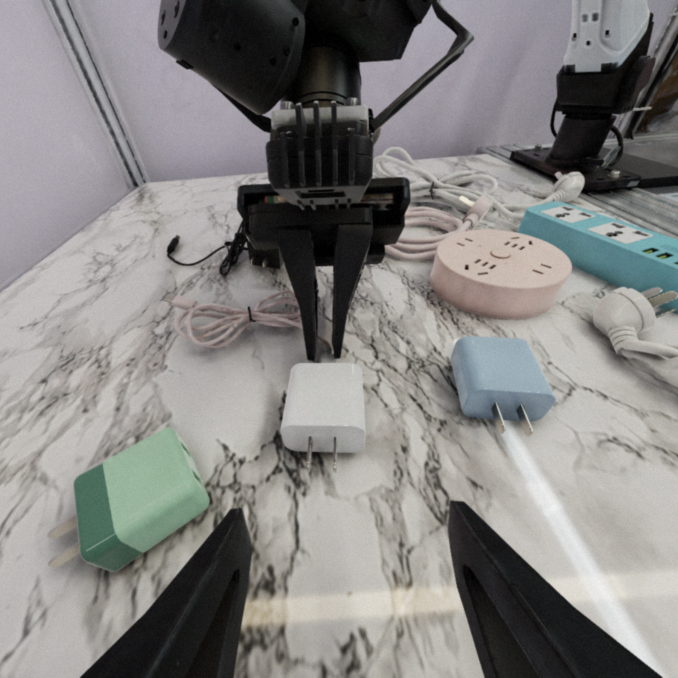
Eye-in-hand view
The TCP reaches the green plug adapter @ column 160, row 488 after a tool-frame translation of 0.078m to the left, 0.024m down and 0.029m forward.
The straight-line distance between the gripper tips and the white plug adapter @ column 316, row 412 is 0.062m.
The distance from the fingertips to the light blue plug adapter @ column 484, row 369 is 0.117m.
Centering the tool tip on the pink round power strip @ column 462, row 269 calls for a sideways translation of 0.101m to the right.
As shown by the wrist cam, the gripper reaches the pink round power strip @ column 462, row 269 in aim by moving up.
